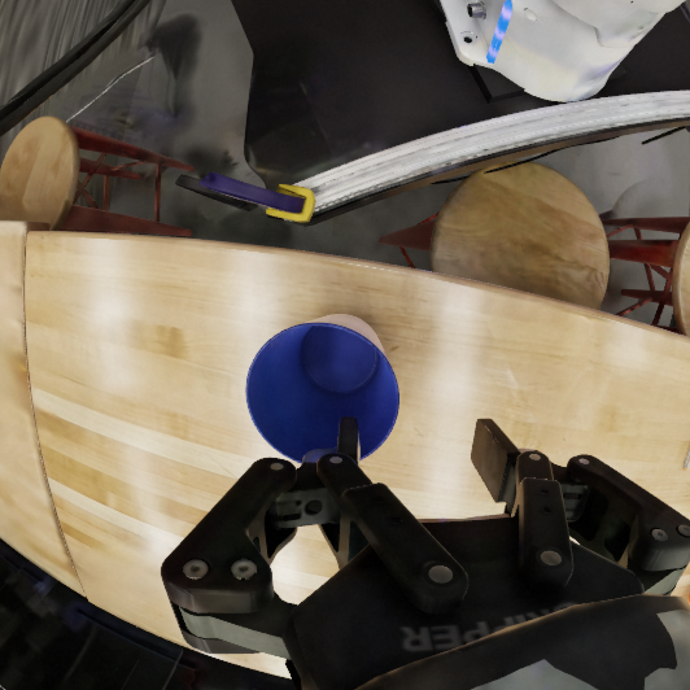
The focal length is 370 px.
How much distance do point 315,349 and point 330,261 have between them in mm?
66

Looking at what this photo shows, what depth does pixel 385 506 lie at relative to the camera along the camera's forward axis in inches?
3.29

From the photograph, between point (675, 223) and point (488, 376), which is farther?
point (675, 223)

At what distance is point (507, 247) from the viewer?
54.2cm

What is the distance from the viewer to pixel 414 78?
26.1 centimetres

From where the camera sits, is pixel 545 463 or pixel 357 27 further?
pixel 357 27

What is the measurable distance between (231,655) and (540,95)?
0.77m

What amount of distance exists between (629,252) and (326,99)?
792mm

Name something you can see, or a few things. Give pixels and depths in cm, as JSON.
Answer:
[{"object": "stool", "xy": [30, 184], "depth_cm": 59.4}]

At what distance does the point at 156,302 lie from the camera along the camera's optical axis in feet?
0.94

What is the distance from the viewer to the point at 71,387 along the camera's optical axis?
0.32 meters

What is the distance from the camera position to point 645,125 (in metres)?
0.24

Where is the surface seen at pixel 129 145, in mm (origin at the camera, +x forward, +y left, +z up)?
(805, 588, 549)

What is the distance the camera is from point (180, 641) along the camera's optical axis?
40.9 cm

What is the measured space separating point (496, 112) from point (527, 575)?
0.33 meters

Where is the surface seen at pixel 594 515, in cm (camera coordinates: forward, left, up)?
(10.3, -8.9, -6.0)

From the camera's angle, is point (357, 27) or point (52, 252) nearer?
point (357, 27)

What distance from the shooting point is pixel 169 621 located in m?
0.40
